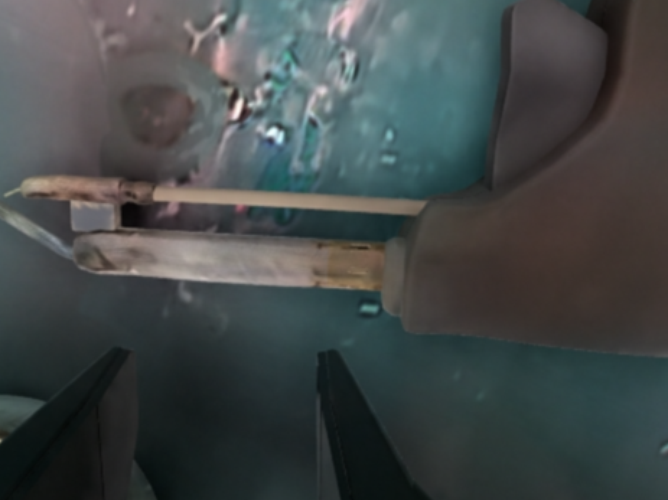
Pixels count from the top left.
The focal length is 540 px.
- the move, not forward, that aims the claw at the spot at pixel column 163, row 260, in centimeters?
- 2.5 centimetres to the left and 0.6 centimetres up
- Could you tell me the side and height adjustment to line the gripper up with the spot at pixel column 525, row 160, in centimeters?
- 6.4 centimetres to the right and 3.3 centimetres up
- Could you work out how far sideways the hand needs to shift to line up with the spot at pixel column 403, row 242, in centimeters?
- 3.7 centimetres to the right
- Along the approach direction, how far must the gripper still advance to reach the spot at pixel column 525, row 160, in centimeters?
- Around 6.3 centimetres
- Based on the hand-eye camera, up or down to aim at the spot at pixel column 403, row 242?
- Up
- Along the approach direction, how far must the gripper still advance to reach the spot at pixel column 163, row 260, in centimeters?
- Around 7.2 centimetres
